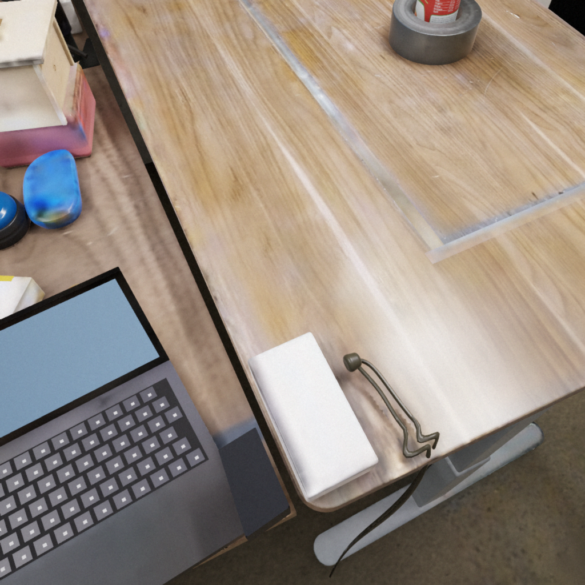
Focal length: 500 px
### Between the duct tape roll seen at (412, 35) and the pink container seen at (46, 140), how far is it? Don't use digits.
Five hundred ninety-three millimetres

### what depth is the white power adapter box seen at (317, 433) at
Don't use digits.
Four hundred fifty-one millimetres

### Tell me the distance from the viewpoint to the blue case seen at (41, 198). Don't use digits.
Seven hundred forty-two millimetres

